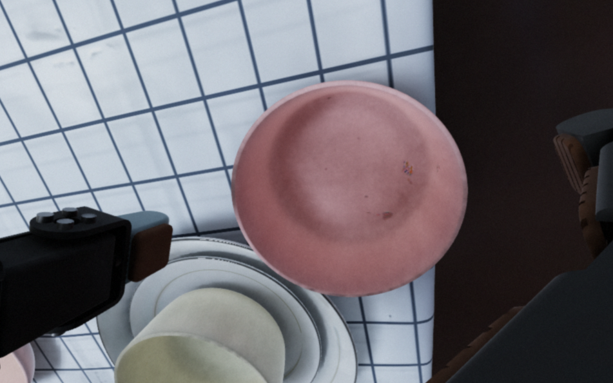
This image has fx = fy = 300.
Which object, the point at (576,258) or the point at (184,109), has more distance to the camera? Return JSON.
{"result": "point at (576,258)"}
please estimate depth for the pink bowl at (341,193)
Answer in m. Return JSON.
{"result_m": 0.196}
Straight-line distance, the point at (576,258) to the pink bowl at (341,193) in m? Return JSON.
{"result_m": 1.111}
